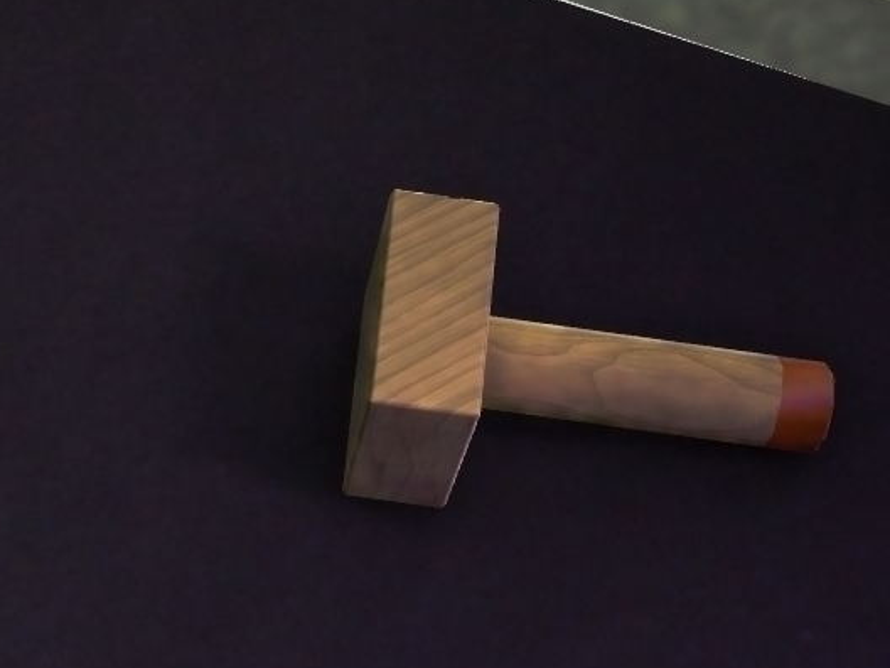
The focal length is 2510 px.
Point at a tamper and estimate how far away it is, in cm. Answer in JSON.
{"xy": [432, 380], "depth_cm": 53.2}
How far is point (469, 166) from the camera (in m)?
0.61
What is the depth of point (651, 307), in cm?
59.1
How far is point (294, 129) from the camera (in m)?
0.62
